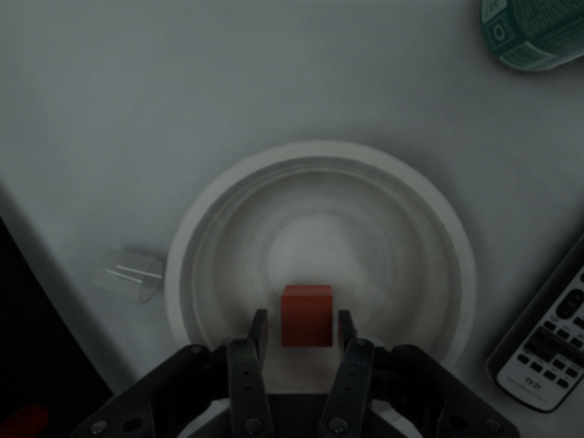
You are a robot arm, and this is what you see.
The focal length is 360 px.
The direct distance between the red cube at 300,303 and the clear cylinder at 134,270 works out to 10.0 cm.
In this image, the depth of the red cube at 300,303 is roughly 20.6 cm.
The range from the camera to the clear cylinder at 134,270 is 22.0 cm.
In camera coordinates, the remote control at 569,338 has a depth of 21.3 cm.
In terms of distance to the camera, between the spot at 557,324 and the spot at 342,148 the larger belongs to the spot at 557,324.
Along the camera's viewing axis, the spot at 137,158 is 23.4 cm out.
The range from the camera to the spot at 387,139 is 22.2 cm.
